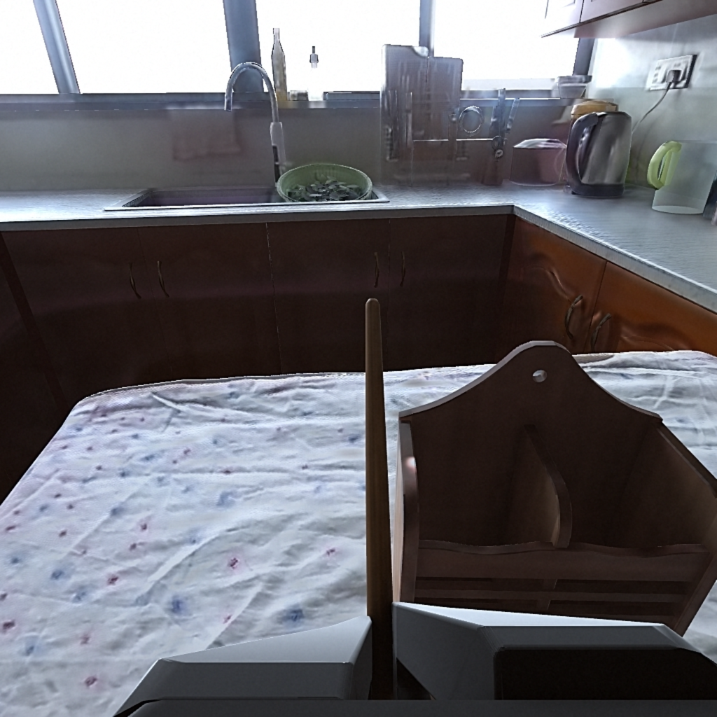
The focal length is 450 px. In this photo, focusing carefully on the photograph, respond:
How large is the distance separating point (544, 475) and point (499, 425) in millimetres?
39

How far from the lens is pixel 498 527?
286 millimetres

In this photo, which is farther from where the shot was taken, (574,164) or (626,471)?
(574,164)

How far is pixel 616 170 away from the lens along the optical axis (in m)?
1.36

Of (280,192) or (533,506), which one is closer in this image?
(533,506)

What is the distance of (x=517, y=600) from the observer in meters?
0.25

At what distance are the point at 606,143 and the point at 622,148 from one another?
1.92 inches

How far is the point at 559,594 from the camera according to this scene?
0.22 metres

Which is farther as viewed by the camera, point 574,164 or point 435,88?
point 435,88

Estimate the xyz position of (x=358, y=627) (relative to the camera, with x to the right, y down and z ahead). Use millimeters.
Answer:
(0, 44, 74)

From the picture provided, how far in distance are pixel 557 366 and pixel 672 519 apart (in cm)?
9.5

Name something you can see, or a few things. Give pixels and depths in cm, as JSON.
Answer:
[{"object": "wooden chopstick", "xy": [379, 529], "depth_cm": 10.7}, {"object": "kettle", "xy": [598, 143], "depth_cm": 133.9}, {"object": "lidded container", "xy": [535, 166], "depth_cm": 156.7}, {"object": "socket", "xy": [669, 77], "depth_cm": 137.8}, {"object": "tall bottle", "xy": [279, 61], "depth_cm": 159.8}]

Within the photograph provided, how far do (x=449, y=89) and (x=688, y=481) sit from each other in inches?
66.30

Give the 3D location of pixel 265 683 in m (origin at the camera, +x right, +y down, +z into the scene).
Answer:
(-0.008, 0.026, 0.037)

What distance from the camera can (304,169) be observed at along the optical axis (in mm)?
1558

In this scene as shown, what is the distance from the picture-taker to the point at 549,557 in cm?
20.4

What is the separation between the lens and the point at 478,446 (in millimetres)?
255

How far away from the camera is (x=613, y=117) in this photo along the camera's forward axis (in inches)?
51.55
